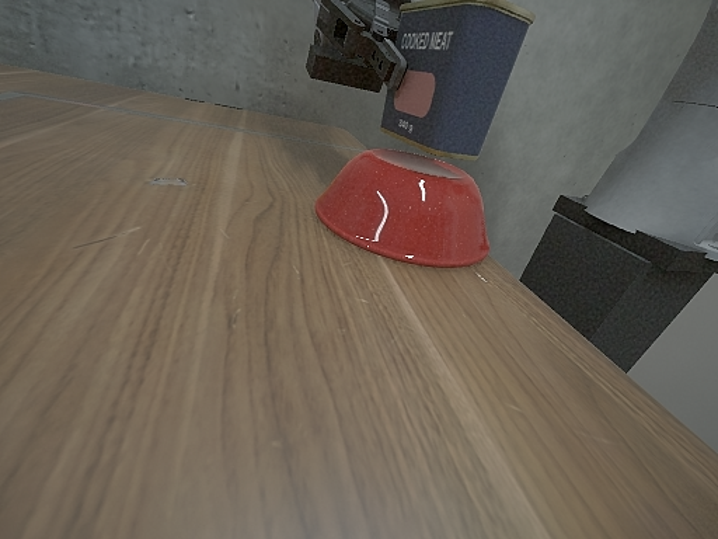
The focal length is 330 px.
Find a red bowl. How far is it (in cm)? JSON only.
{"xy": [424, 208], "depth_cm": 23.5}
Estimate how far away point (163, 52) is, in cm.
61.5
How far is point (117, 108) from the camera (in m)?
0.460
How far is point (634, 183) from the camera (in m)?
0.396
